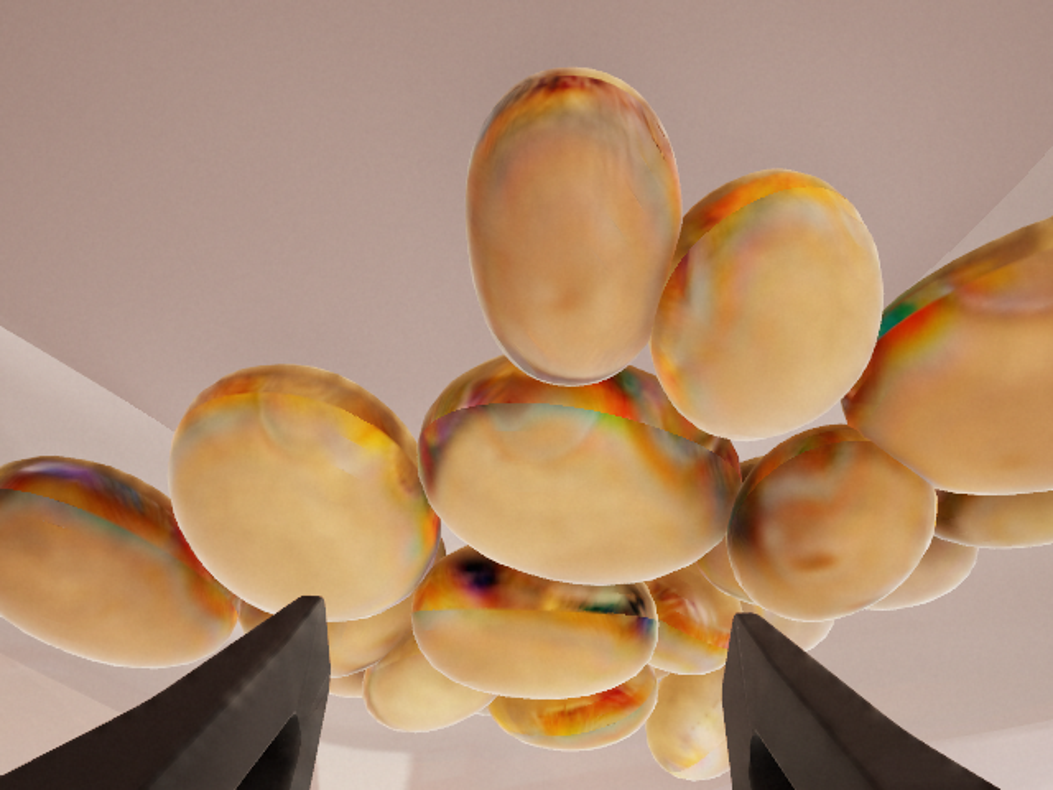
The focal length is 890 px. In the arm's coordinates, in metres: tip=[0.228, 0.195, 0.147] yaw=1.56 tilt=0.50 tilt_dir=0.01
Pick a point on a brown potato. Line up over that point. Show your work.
Brown potato: pixel (547, 300)
Spot straight below the gripper: (534, 299)
Gap right in the image ≈ 0.002 m
Gap up in the image ≈ 0.001 m
Image right, in the arm's axes = (cos(yaw), sin(yaw)) = (cos(1.56), sin(1.56)) = (0.011, 1.000)
Image up, in the arm's axes = (-sin(yaw), cos(yaw)) = (-1.000, 0.011)
Move = gap right × image right + gap up × image up = 0.002 × (0.011, 1.000) + 0.001 × (-1.000, 0.011) = (-0.001, 0.002) m
New position = tip + move = (0.228, 0.195) + (-0.001, 0.002) = (0.227, 0.197) m
Length of the move = √((-0.001)² + 0.002²) = 0.002 m
Already lined up (within 0.02 m)? 0.002 < 0.02, so yes
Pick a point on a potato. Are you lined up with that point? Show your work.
Potato: pixel (798, 295)
Spot straight below the gripper: (534, 299)
Gap right in the image ≈ 0.042 m
Gap up in the image ≈ 0.006 m
Image right, in the arm's axes = (cos(yaw), sin(yaw)) = (cos(1.56), sin(1.56)) = (0.011, 1.000)
Image up, in the arm's axes = (-sin(yaw), cos(yaw)) = (-1.000, 0.011)
Move = gap right × image right + gap up × image up = 0.042 × (0.011, 1.000) + 0.006 × (-1.000, 0.011) = (-0.006, 0.042) m
New position = tip + move = (0.228, 0.195) + (-0.006, 0.042) = (0.222, 0.237) m
Length of the move = √((-0.006)² + 0.042²) = 0.042 m
Lined up (within 0.02 m)? 0.042 ≥ 0.02, so no
